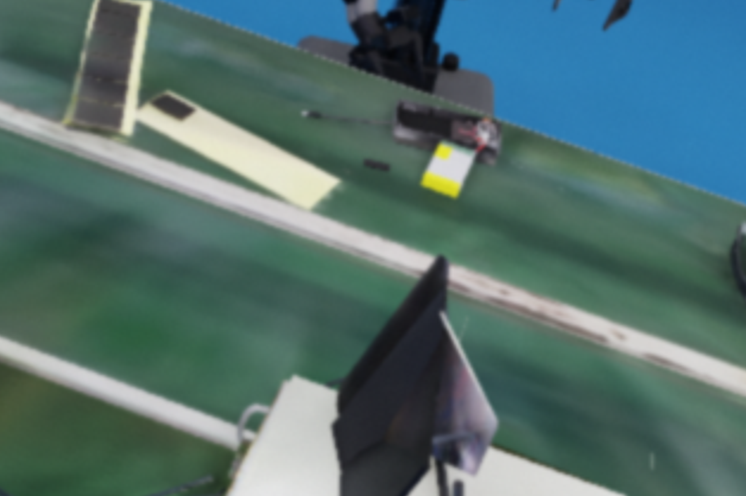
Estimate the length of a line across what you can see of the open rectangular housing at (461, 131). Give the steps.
Actual size: about 17.4 cm
Endpoints: (394, 116), (501, 141)
Apparent size = sqrt((501 - 394)^2 + (141 - 116)^2) = 110 px
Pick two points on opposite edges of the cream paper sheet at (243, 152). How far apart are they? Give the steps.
Actual size: about 31.1 cm
Endpoints: (146, 102), (323, 194)
Apparent size = sqrt((323 - 146)^2 + (194 - 102)^2) = 199 px
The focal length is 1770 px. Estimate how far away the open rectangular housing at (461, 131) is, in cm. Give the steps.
Depth = focal length * actual size / apparent size = 1770 * 17.4 / 110 = 280.0 cm
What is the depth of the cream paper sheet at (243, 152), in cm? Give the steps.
Depth = focal length * actual size / apparent size = 1770 * 31.1 / 199 = 276.6 cm
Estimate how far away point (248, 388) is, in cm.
226.3
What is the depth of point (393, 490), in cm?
182.9
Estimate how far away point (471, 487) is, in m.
2.028
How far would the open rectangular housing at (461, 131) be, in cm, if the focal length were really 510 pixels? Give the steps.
Depth = focal length * actual size / apparent size = 510 * 17.4 / 110 = 80.7 cm
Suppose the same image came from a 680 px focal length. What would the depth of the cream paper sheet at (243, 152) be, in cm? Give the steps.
Depth = focal length * actual size / apparent size = 680 * 31.1 / 199 = 106.3 cm
